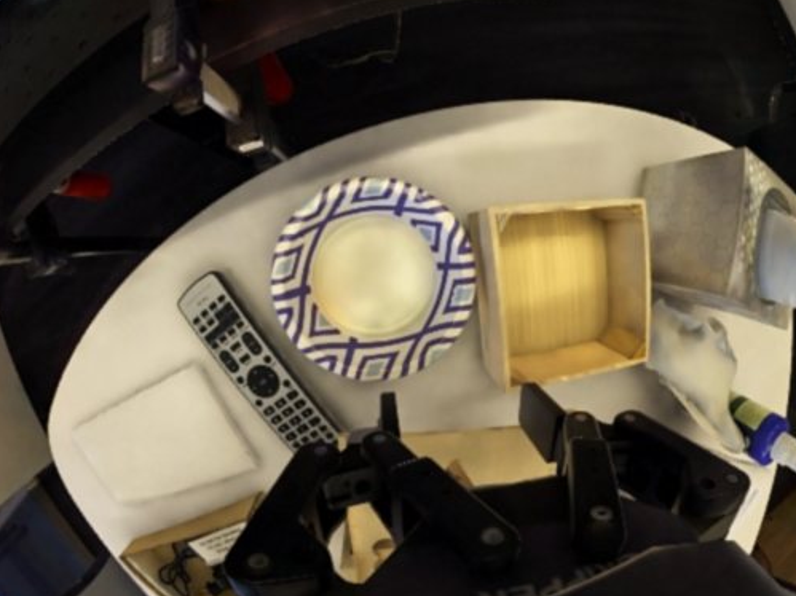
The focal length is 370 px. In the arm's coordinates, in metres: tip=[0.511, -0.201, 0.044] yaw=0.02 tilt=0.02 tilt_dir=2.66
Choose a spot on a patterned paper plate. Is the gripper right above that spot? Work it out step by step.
Patterned paper plate: at (372, 279)
Spot straight below the gripper: (427, 336)
Offset right in the picture ≈ -0.041 m
Offset up in the picture ≈ 0.043 m
Picture right, in the arm's axes = (cos(yaw), sin(yaw)) = (cos(0.02), sin(0.02)) = (1.000, 0.020)
Picture up, in the arm's axes = (-sin(yaw), cos(yaw)) = (-0.020, 1.000)
Move = offset right * picture right + offset up * picture up = -0.041 * (1.000, 0.020) + 0.043 * (-0.020, 1.000) = (-0.042, 0.042) m
Goal = tip + move = (0.511, -0.201) + (-0.042, 0.042) = (0.469, -0.159) m
Length of the move = sqrt((-0.042)^2 + 0.042^2) = 0.059 m
Lined up (within 0.02 m)? 0.059 >= 0.02, so no
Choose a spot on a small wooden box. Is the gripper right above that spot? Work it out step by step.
Small wooden box: at (571, 321)
Spot straight below the gripper: (427, 336)
Offset right in the picture ≈ 0.135 m
Offset up in the picture ≈ 0.001 m
Picture right, in the arm's axes = (cos(yaw), sin(yaw)) = (cos(0.02), sin(0.02)) = (1.000, 0.020)
Picture up, in the arm's axes = (-sin(yaw), cos(yaw)) = (-0.020, 1.000)
Move = offset right * picture right + offset up * picture up = 0.135 * (1.000, 0.020) + 0.001 * (-0.020, 1.000) = (0.135, 0.004) m
Goal = tip + move = (0.511, -0.201) + (0.135, 0.004) = (0.646, -0.197) m
Length of the move = sqrt(0.135^2 + 0.004^2) = 0.135 m
Lined up (within 0.02 m)? 0.135 >= 0.02, so no
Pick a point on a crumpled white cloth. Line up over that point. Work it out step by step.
Crumpled white cloth: at (697, 349)
Spot straight below the gripper: (427, 336)
Offset right in the picture ≈ 0.243 m
Offset up in the picture ≈ -0.016 m
Picture right, in the arm's axes = (cos(yaw), sin(yaw)) = (cos(0.02), sin(0.02)) = (1.000, 0.020)
Picture up, in the arm's axes = (-sin(yaw), cos(yaw)) = (-0.020, 1.000)
Move = offset right * picture right + offset up * picture up = 0.243 * (1.000, 0.020) + (-0.016) * (-0.020, 1.000) = (0.243, -0.011) m
Goal = tip + move = (0.511, -0.201) + (0.243, -0.011) = (0.754, -0.212) m
Length of the move = sqrt(0.243^2 + (-0.011)^2) = 0.243 m
Lined up before moving (within 0.02 m)? 0.243 >= 0.02, so no
